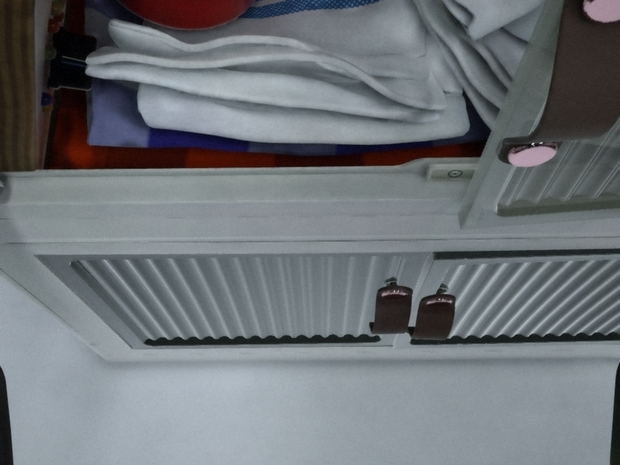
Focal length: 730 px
Is the spot at pixel (427,4) left or right of the gripper, and by how much (inches)? Answer: Right by 1.9 inches.
wrist cam: the spot at pixel (583,20) above or below the jaws' center line, how far
Measure in inches. Answer: Up by 2.6 inches.
lateral/vertical alignment correction for the spot at pixel (8,186)
Measure in inches. Answer: Left by 5.0 inches, up by 0.6 inches.
what is distance of the spot at pixel (427,4) to the camera
Measure in inches. Answer: 12.2 inches.
How far sideways must you move the gripper to be aligned with the spot at pixel (583,20) (inches)? Answer: Right by 2.5 inches.
Compute the up-down displacement of the spot at pixel (427,4) from the gripper's pointing axis in the end effector's frame. Measure in inches. Answer: Up by 3.6 inches.
